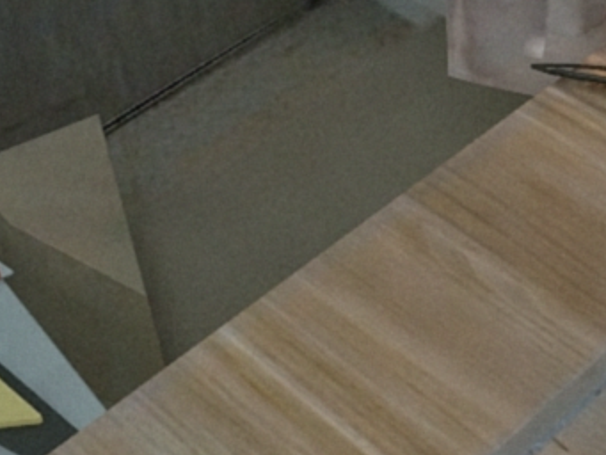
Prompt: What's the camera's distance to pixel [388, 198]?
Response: 7.4ft

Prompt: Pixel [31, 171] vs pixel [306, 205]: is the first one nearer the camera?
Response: yes

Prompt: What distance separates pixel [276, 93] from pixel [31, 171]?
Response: 2.3ft

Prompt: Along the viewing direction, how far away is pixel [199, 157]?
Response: 7.8ft

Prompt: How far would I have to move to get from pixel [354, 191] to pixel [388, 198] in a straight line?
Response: 0.2ft

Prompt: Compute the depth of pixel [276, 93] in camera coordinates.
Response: 8.2ft

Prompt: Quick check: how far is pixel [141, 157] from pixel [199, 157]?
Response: 0.4ft

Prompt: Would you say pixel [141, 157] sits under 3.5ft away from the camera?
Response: no

